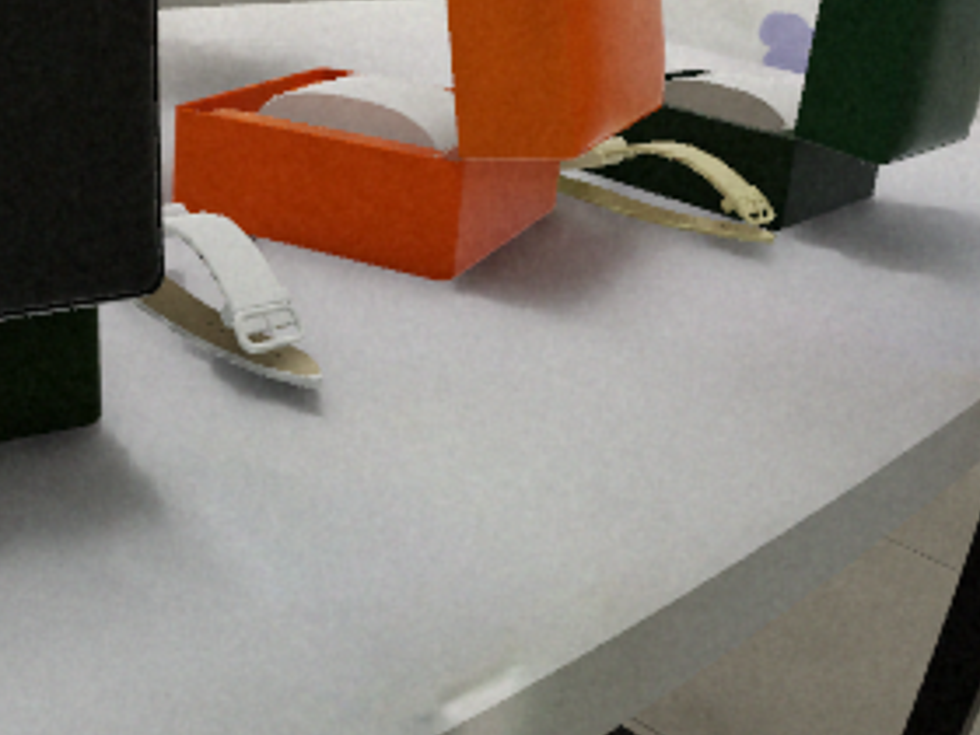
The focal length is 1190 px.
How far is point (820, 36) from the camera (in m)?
0.407
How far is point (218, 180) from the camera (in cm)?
38.0
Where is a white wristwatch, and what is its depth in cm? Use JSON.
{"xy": [243, 323], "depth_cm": 27.3}
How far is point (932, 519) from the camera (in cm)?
167.8
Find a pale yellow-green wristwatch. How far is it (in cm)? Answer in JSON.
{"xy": [624, 204], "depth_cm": 44.5}
